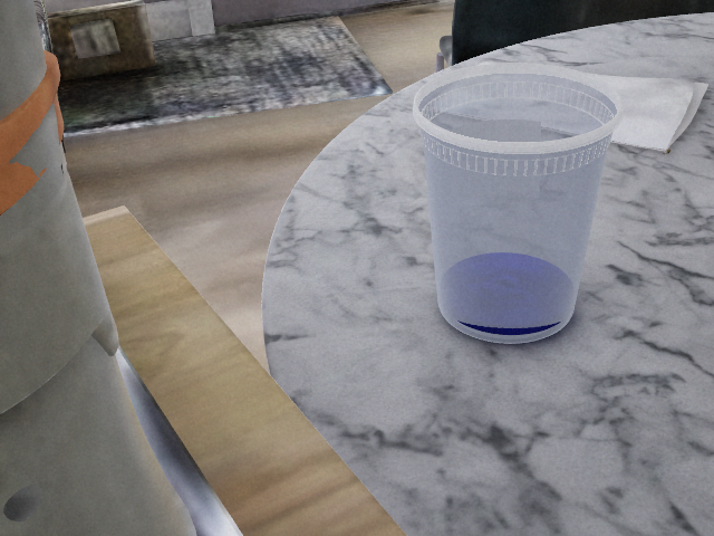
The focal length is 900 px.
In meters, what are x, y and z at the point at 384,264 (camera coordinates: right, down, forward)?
(0.019, -0.003, 0.625)

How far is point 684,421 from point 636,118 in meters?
0.393

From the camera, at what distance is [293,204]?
2.310ft

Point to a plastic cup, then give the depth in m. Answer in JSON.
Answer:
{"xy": [512, 191], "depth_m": 0.476}

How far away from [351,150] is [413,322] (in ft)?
0.854

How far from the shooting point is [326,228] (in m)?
0.671

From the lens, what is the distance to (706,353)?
52.7cm

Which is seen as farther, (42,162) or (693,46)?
(693,46)

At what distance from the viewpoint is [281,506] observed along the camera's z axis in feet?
1.228

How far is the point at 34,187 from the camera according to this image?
0.651ft

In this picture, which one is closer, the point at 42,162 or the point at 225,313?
the point at 42,162

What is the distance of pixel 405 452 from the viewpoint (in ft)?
1.539

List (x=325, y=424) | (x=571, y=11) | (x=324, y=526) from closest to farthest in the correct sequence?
(x=324, y=526) < (x=325, y=424) < (x=571, y=11)

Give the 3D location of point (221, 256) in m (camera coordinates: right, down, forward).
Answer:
(-0.314, -0.027, 2.080)

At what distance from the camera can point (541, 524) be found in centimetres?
42.5

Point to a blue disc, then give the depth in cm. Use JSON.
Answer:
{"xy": [494, 329], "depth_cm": 53.6}

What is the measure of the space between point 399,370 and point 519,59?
21.00 inches

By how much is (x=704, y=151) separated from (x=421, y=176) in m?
0.240

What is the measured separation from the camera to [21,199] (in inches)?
7.65
